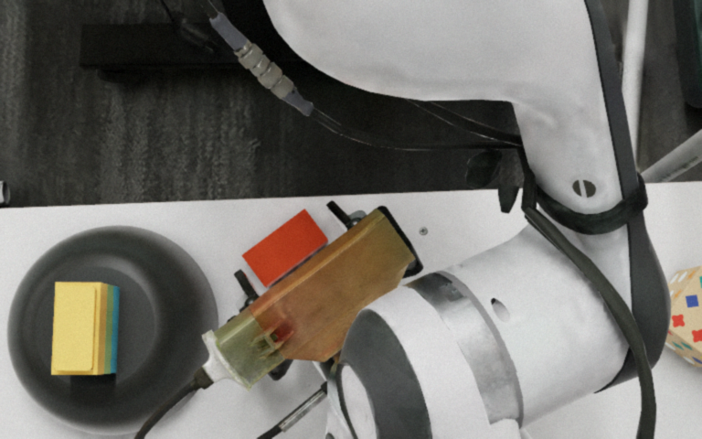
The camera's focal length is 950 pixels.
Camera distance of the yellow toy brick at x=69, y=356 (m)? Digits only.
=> 0.653
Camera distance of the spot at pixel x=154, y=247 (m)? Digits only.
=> 0.750
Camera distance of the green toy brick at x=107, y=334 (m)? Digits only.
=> 0.684
